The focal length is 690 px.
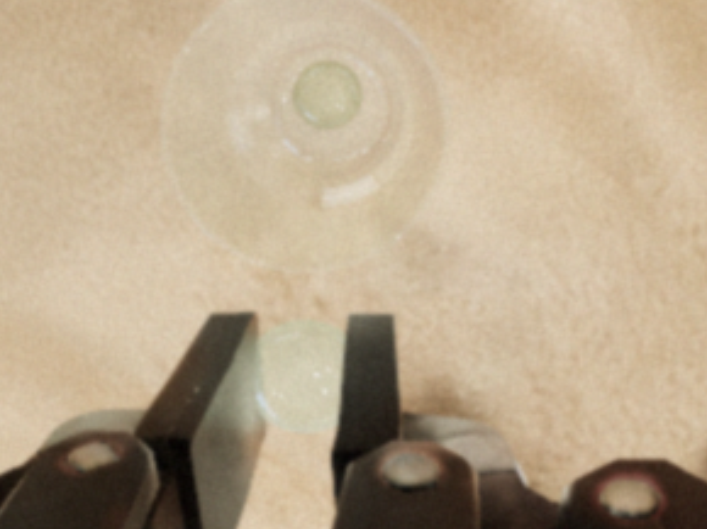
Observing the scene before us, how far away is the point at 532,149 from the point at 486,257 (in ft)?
0.102

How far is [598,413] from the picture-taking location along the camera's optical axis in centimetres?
19.5

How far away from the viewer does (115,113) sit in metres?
0.177

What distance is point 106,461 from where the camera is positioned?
0.198ft

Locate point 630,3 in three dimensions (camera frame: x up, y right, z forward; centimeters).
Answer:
(6.6, 7.1, 16.0)

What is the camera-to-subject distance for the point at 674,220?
0.579 feet

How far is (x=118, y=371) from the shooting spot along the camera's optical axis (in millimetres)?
200

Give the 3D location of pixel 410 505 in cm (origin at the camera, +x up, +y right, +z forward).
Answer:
(-2.0, 0.5, 5.5)

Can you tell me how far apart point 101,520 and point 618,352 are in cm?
16.7

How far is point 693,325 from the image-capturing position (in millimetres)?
185

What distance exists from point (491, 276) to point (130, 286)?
101mm

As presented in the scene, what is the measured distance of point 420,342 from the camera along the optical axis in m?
0.191

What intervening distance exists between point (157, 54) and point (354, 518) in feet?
0.489

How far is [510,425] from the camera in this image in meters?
0.198
